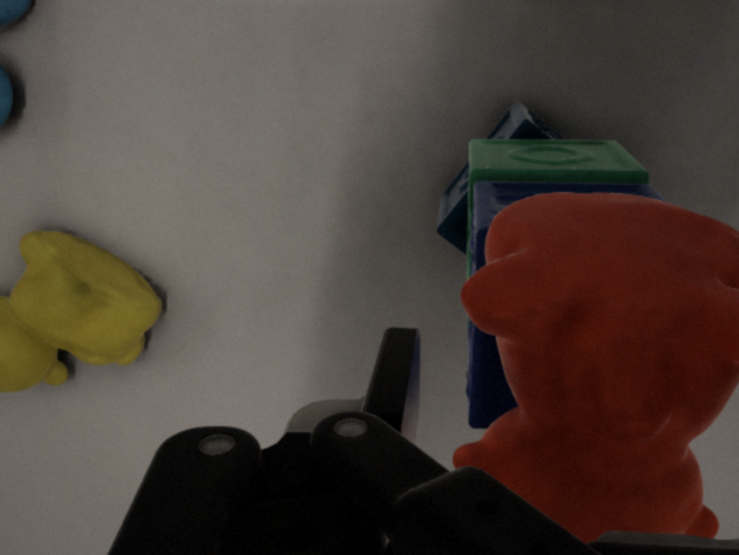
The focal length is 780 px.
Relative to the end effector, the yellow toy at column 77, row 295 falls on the left.
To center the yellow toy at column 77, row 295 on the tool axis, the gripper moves 20.6 cm left and 5.3 cm down.
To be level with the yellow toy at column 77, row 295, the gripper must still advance 15.4 cm.
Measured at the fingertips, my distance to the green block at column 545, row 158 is 9.6 cm.
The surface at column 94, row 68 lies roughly 26.9 cm from the fingertips.
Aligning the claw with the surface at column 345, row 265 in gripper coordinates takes 9.1 cm left and 4.6 cm down.
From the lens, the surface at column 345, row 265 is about 36.0 cm away.
